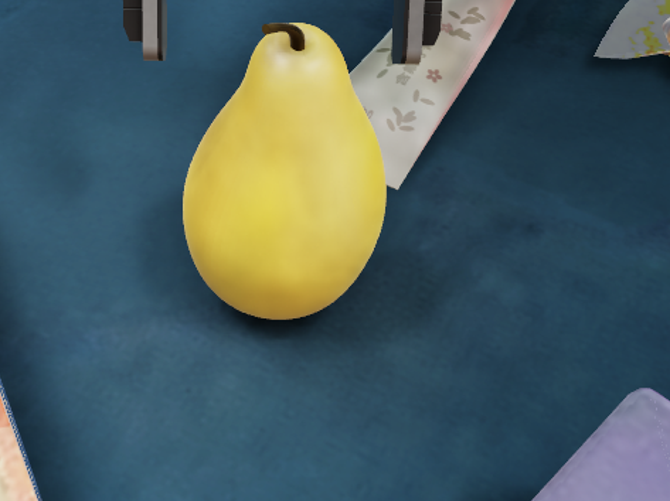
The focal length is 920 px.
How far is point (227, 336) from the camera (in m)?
0.345
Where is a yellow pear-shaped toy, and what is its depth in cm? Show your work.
Location: (318, 212)
Endpoints: (229, 304), (349, 78)
Size in pixels = √((349 - 229)² + (304 - 78)²) = 256 px
Real size ≈ 9.1 cm
Depth = focal length × real size / size in pixels = 920 × 9.1 / 256 = 32.7 cm
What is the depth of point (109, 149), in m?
0.403
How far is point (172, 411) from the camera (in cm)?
32.6
